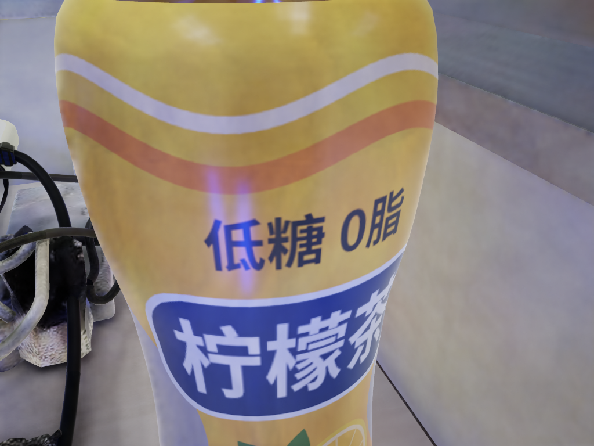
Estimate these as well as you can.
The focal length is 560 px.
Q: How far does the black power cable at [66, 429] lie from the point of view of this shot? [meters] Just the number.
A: 0.226
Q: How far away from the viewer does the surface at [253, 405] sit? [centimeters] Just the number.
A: 10.7
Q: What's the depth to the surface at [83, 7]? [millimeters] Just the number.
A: 81
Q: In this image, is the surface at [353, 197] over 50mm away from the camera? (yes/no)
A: Yes.
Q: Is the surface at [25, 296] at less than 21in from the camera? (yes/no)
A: Yes.
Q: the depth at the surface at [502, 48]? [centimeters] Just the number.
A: 17.3
